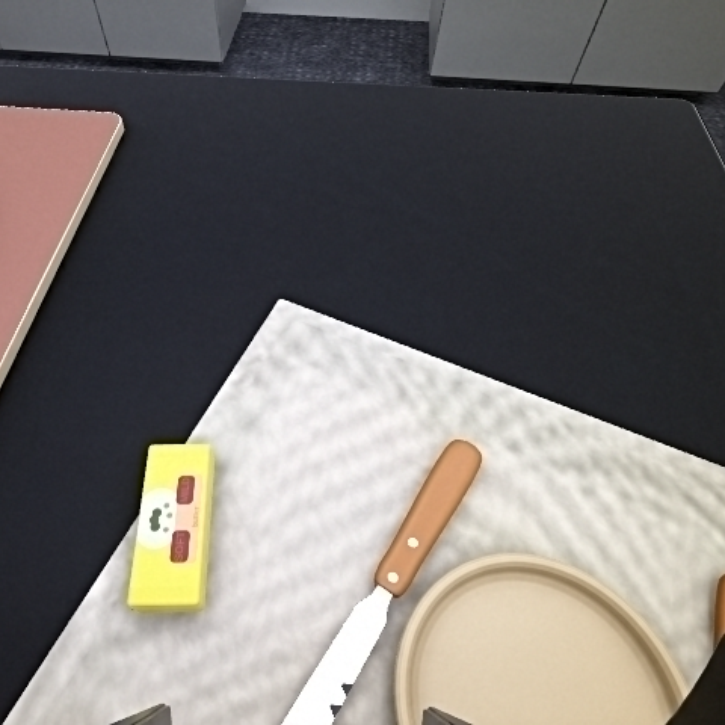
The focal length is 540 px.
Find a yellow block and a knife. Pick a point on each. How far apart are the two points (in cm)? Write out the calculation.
Yellow block: at (165, 546), depth ≈ 26.0 cm
Knife: at (441, 500), depth ≈ 28.0 cm
Difference across the image ≈ 13.8 cm
Depth difference = 28.0 - 26.0 = 2.0 cm
Distance = √(difference across the image² + depth difference²) = √(13.8² + 2.0²) = 13.9 cm
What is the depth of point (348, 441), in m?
0.311
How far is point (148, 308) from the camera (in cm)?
37.1
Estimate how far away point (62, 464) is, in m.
0.309
